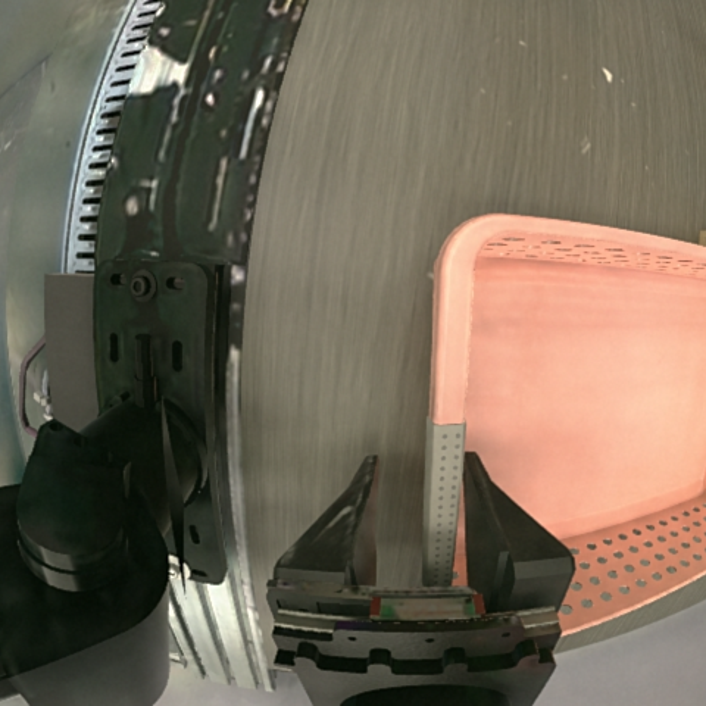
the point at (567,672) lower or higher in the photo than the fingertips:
lower
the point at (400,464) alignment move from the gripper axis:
left 1.0 cm / down 1.6 cm
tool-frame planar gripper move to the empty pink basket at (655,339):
right 16.2 cm / up 5.5 cm
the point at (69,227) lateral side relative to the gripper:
left
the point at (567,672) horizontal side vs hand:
right
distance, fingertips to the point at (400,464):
4.3 cm
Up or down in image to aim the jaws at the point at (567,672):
down
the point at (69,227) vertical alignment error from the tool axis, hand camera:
up 13.6 cm
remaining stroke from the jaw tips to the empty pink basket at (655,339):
6.3 cm
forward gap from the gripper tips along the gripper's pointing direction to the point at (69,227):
1.7 cm
